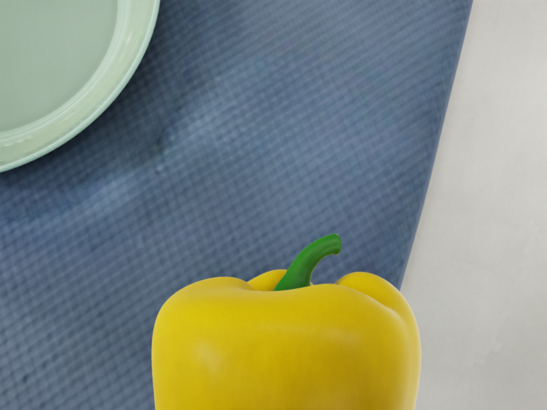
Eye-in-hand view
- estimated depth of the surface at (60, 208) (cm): 21.5
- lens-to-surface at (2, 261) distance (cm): 21.1
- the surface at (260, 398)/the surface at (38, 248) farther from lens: surface at (38, 248)
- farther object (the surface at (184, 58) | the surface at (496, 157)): surface at (496, 157)
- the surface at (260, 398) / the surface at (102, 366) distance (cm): 14.1
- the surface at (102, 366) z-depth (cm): 20.0
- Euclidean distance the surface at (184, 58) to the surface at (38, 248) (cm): 12.7
